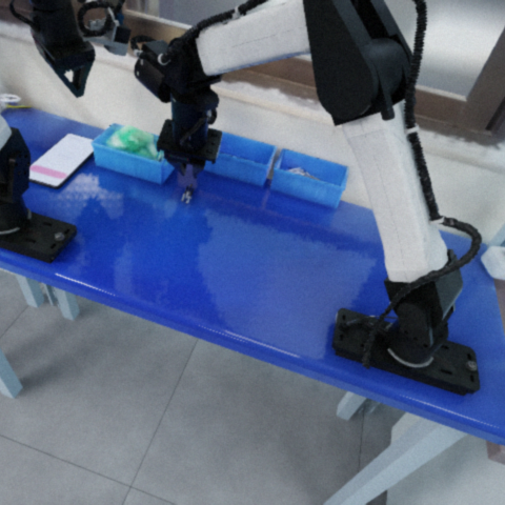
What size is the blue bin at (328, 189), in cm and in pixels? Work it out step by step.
Real size ≈ 14.0 cm
Opposite edges: (273, 168), (345, 188)
Size in pixels = √((345 − 273)² + (188 − 168)²) = 75 px
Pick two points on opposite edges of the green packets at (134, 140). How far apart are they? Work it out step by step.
Real size ≈ 8.4 cm
Opposite edges: (112, 134), (154, 146)
Size in pixels = √((154 − 112)² + (146 − 134)²) = 44 px
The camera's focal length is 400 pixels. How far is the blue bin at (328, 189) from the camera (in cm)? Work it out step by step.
Depth = focal length × real size / size in pixels = 400 × 14.0 / 75 = 74.7 cm
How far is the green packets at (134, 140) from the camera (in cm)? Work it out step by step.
Depth = focal length × real size / size in pixels = 400 × 8.4 / 44 = 76.4 cm
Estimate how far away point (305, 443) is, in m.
1.225
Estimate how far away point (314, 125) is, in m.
0.779
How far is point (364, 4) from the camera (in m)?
0.420
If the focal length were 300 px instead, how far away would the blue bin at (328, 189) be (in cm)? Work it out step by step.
Depth = focal length × real size / size in pixels = 300 × 14.0 / 75 = 56.0 cm
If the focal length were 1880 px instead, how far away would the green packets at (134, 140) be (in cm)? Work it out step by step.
Depth = focal length × real size / size in pixels = 1880 × 8.4 / 44 = 358.9 cm
